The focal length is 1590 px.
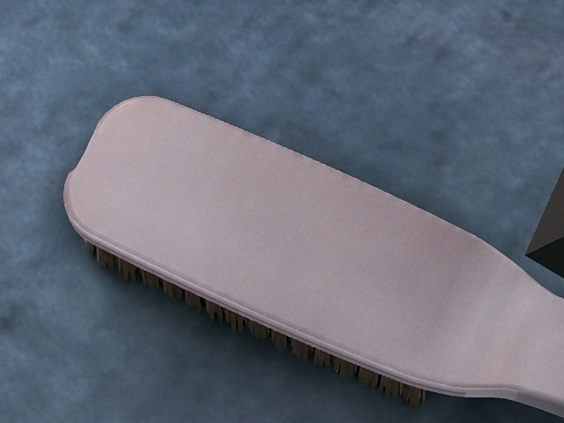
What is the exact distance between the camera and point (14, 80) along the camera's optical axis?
1.307 ft

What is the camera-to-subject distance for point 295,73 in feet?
1.307

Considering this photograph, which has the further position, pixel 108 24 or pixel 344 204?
pixel 108 24

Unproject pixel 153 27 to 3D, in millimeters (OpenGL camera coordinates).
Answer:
(-33, 47, -404)

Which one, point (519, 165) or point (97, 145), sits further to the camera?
point (519, 165)

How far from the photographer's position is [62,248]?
0.380 meters

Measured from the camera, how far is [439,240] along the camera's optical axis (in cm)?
34.6

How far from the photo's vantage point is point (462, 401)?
1.195 ft

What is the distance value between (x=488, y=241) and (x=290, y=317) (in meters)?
0.064

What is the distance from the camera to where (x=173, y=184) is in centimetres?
35.2

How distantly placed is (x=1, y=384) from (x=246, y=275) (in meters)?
0.067

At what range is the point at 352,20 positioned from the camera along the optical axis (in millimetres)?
404

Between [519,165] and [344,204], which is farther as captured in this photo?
[519,165]

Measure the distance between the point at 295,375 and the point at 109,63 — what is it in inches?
3.71

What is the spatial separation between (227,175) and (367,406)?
6.2cm

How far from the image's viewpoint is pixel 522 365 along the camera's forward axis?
333 millimetres

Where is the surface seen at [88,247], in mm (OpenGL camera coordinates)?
(-46, -9, -378)

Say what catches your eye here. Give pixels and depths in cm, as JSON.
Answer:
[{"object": "pale pink brush", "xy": [353, 250], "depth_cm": 34.6}]
